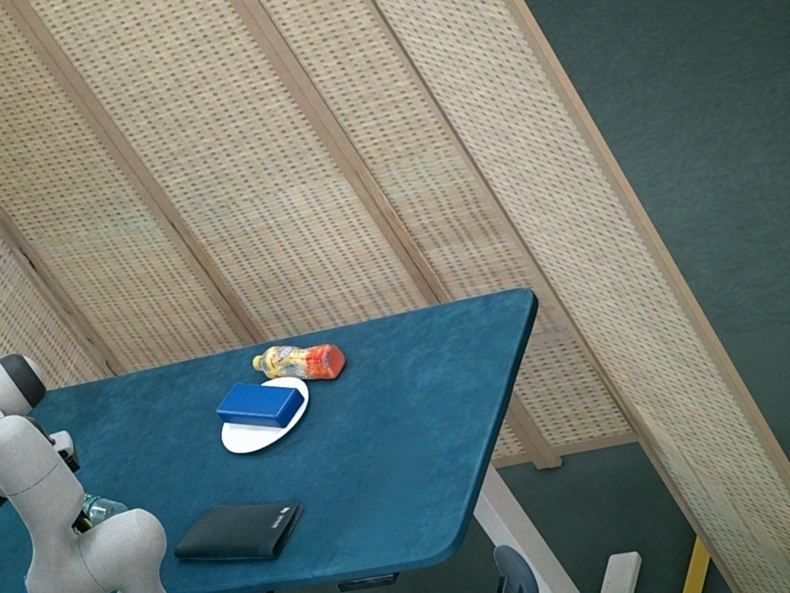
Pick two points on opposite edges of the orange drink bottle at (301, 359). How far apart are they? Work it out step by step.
True size ≈ 6.2 cm
Edge pixels: (301, 349), (302, 378)
Size in the image = sqrt((302 - 301)^2 + (378 - 349)^2) = 29 px
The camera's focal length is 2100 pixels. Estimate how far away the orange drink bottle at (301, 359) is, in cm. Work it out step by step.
Depth = focal length * true size / size in the image = 2100 * 6.2 / 29 = 449.0 cm
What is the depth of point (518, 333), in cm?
405.6
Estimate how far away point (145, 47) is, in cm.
438.3
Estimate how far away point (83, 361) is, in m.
5.12
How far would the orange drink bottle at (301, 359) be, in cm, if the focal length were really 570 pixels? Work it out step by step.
Depth = focal length * true size / size in the image = 570 * 6.2 / 29 = 121.9 cm
